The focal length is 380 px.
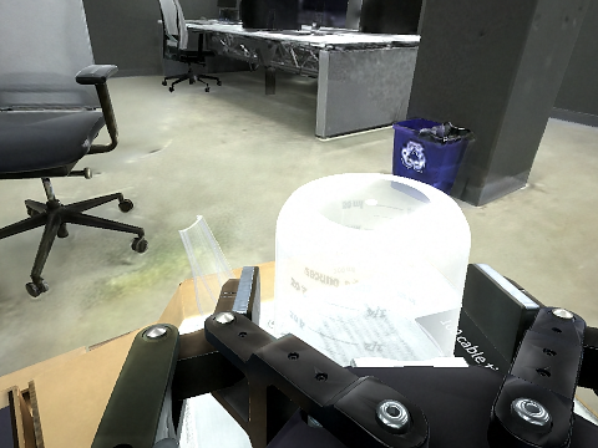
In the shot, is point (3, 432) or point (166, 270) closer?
point (3, 432)

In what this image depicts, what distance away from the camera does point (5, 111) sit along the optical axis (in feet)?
5.07

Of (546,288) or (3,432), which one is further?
(546,288)

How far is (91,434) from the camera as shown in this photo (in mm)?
232

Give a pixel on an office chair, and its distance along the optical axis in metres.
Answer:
(36, 60), 1.464 metres

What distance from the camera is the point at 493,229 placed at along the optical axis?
6.326 ft

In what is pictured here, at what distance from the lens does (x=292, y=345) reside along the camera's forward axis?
0.09m

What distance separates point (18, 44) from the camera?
56.32 inches

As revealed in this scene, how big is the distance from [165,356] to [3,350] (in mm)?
1415

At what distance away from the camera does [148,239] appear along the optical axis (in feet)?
5.66

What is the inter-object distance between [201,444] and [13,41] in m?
1.82

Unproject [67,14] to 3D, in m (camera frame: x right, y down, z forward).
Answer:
(-0.868, -0.786, 1.416)

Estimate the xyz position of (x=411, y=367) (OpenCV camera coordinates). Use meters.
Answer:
(0.028, 0.036, 0.095)

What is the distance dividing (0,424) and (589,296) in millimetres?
1823

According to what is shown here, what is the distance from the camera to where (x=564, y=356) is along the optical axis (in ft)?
0.30

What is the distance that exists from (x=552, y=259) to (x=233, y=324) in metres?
1.97

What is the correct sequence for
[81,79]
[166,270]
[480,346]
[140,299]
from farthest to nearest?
[166,270], [140,299], [81,79], [480,346]

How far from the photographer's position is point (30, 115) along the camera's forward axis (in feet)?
4.82
